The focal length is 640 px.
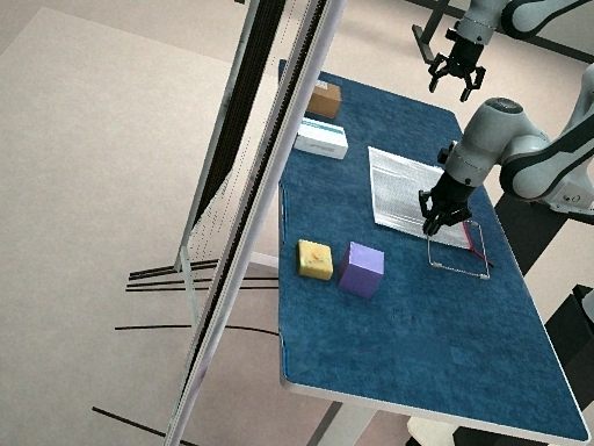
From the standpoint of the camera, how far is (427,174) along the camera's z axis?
1744mm

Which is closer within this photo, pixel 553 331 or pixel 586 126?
pixel 586 126

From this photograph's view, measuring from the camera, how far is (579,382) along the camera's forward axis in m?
1.528

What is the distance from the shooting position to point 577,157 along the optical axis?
114.8 centimetres

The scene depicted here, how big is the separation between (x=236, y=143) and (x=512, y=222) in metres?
1.025

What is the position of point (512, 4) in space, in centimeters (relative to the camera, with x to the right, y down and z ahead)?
(51.1, -52.0, 151.8)

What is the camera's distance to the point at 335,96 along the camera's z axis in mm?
1800

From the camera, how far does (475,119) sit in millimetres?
1253

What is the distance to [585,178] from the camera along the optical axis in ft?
5.902

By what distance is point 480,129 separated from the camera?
1240mm

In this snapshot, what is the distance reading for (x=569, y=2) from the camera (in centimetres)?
149.1

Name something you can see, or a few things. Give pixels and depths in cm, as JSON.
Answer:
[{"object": "yellow block", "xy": [306, 257], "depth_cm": 127.2}, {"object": "purple block", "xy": [360, 275], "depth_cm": 124.7}]

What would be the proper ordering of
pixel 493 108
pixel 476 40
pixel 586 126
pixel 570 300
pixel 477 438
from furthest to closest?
pixel 477 438 → pixel 476 40 → pixel 570 300 → pixel 493 108 → pixel 586 126

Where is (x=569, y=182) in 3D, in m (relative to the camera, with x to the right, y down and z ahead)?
(0.758, -0.111, 1.779)

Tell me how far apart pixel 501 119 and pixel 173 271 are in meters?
1.300

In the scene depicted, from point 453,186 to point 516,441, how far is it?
0.785 metres

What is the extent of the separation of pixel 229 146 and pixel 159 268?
481 mm

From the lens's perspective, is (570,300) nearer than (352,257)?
No
